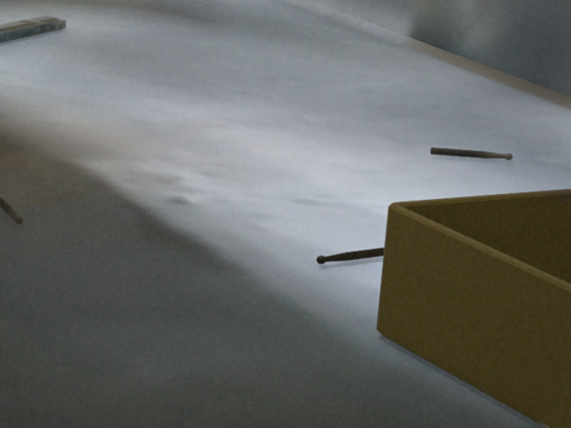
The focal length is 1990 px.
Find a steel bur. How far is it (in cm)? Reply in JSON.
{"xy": [476, 153], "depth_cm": 54.2}
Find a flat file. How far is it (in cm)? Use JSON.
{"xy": [36, 25], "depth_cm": 67.2}
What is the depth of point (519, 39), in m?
0.65
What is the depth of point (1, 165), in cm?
49.7
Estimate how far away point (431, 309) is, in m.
0.37
